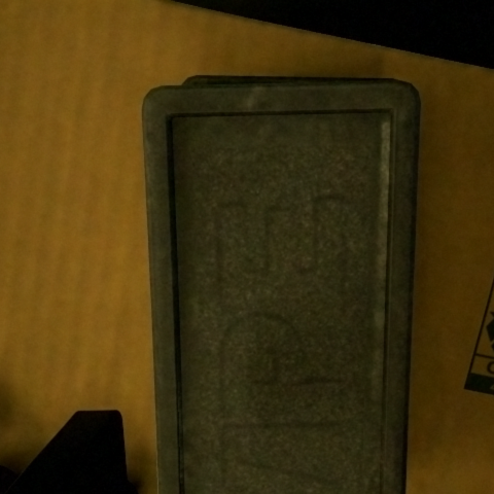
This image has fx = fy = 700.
Please say distance from gripper finger tip until the grey long block.
2.4 cm.
Compute the distance between the fingertips and the point at (x=220, y=130).
5.8 cm.
left or right of the jaws: the point at (x=34, y=320)
Left.
